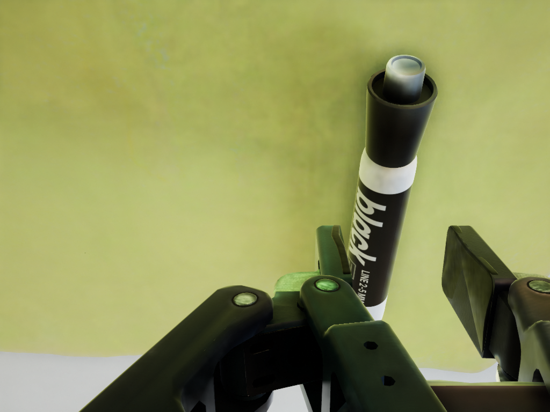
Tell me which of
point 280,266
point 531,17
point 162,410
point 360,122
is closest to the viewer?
point 162,410

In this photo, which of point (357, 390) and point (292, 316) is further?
point (292, 316)

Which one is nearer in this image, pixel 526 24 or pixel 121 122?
pixel 526 24

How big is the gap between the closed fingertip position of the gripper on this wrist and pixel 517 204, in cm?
6.5

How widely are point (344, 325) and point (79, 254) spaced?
0.16 m

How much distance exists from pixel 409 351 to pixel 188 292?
119 mm

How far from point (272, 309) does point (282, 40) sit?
7.8cm

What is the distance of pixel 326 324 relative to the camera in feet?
0.35

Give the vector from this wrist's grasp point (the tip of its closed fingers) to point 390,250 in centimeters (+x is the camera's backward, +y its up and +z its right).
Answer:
(-2.4, -0.1, 0.5)

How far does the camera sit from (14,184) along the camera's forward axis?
202 mm

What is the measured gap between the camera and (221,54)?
158 millimetres

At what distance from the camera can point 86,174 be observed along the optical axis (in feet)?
0.65

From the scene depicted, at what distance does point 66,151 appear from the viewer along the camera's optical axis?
0.19 metres

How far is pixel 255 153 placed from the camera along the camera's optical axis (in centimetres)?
18.6

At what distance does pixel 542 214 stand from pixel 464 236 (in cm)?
7.3

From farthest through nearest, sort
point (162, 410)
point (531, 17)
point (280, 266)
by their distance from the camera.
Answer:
1. point (280, 266)
2. point (531, 17)
3. point (162, 410)

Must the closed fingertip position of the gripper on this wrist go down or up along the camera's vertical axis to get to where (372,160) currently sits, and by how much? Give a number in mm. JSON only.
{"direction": "up", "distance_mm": 28}

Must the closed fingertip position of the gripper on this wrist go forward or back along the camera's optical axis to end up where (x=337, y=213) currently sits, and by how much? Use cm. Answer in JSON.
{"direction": "forward", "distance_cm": 4.0}

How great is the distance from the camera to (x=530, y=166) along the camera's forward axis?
0.618ft

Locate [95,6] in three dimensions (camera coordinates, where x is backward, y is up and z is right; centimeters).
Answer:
(-14.9, 5.4, -4.8)

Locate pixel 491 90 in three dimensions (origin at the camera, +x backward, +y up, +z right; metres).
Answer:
(-0.165, 0.035, 0.065)

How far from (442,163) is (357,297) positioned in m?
0.09

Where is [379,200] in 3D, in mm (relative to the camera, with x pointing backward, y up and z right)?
(-171, 2, 33)

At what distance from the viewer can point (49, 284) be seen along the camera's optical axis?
248 mm

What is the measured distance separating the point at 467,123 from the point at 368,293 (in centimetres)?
7.3

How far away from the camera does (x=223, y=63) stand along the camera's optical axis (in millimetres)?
160

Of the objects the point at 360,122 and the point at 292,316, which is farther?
the point at 360,122
